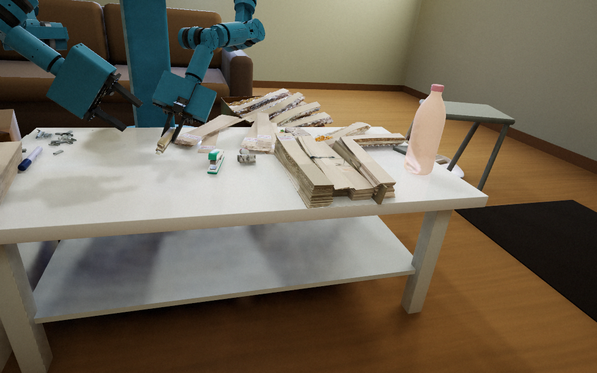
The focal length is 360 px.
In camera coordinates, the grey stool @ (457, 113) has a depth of 178.0 cm.
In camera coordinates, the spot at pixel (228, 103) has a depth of 175.4 cm.
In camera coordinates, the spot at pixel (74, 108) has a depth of 81.3 cm.
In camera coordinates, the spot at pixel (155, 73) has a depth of 136.6 cm.
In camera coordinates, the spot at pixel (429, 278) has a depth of 110.0 cm.
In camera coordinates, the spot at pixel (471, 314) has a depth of 117.2 cm.
